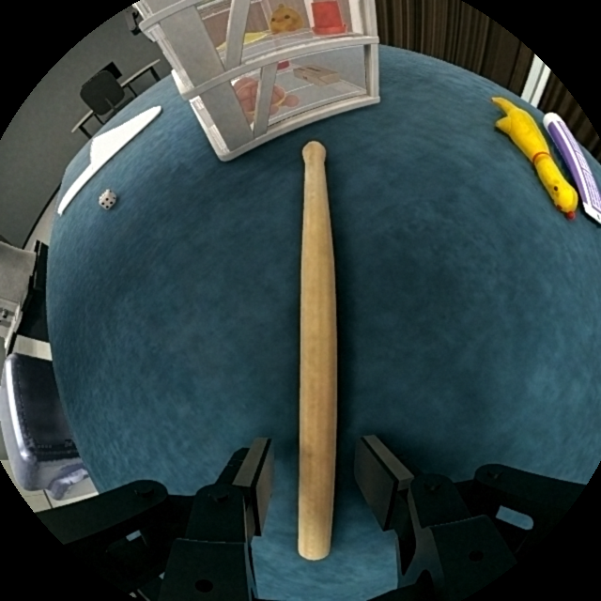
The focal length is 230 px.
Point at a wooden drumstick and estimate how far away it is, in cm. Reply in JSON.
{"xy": [310, 523], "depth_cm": 6.7}
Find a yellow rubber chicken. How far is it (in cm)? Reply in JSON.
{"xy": [498, 124], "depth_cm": 11.5}
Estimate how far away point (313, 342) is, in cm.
9.0
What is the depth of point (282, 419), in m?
0.10
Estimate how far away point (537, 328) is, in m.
0.08
